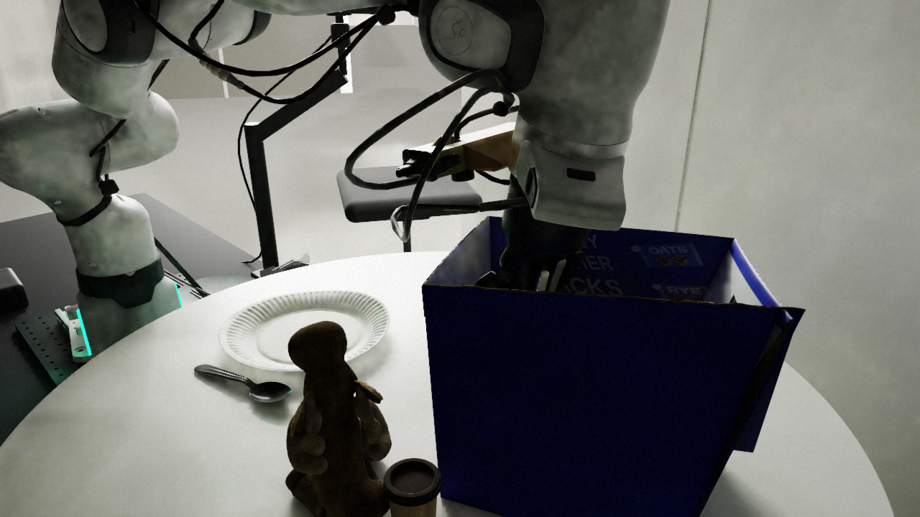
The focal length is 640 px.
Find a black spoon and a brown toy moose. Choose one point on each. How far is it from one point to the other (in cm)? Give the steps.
Black spoon: pixel (259, 393), depth ≈ 75.5 cm
Brown toy moose: pixel (325, 490), depth ≈ 54.1 cm
Difference across the image ≈ 12.7 cm
Depth difference = 75.5 - 54.1 = 21.4 cm
Distance = √(difference across the image² + depth difference²) = √(12.7² + 21.4²) = 24.9 cm
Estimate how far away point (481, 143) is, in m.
0.53
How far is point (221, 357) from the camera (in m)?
0.83
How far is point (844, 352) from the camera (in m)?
1.01
